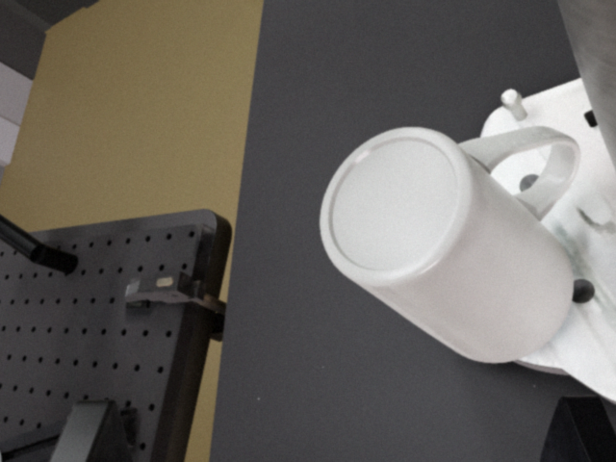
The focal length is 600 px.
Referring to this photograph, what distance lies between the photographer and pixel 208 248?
534 mm

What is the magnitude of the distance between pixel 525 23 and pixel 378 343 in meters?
0.24

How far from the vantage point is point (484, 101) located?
40.2 cm

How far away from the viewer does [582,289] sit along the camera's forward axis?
1.003 feet

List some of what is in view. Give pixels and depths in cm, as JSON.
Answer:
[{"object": "white mug", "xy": [473, 251], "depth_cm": 22.3}]

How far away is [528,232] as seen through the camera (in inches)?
10.24

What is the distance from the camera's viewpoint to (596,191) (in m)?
0.32

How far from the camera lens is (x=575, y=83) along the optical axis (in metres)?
0.35

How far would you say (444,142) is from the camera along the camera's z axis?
0.23 metres

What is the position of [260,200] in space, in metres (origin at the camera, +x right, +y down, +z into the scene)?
(-0.040, -0.025, 0.498)

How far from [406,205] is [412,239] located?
0.01 metres

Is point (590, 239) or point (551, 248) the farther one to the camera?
point (590, 239)

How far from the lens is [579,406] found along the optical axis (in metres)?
0.11

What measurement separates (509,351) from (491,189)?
0.339 feet

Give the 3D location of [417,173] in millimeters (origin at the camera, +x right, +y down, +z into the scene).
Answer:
(43, -23, 235)

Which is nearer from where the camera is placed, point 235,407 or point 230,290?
point 235,407

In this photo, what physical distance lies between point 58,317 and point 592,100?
21.55 inches

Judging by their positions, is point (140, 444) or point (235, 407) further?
point (140, 444)
